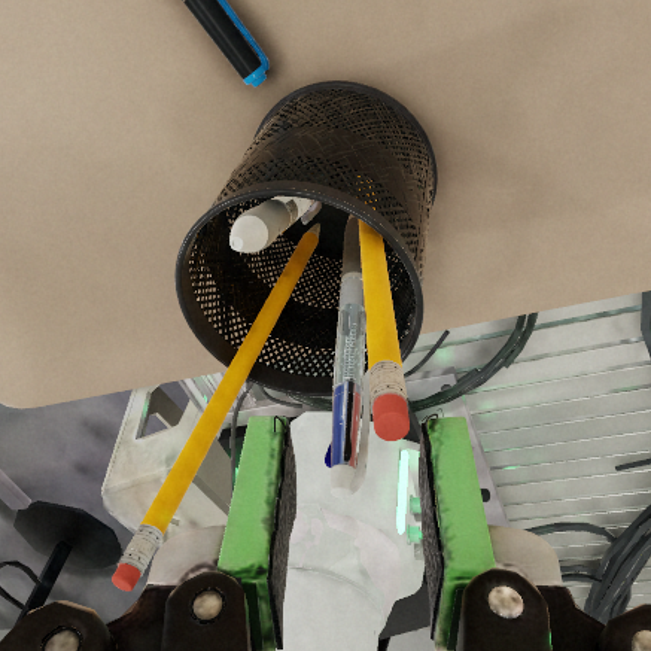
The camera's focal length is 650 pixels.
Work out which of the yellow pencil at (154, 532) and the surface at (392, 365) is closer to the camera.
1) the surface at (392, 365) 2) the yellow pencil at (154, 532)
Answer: 1
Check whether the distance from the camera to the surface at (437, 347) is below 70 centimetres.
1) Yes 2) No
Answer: 1
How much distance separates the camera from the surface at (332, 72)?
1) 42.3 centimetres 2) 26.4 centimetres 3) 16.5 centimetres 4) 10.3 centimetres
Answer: 2
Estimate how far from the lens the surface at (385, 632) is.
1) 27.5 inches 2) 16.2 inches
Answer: 1
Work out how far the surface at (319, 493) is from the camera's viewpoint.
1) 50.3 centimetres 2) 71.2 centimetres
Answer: 1
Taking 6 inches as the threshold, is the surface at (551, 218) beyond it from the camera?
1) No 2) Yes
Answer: 2
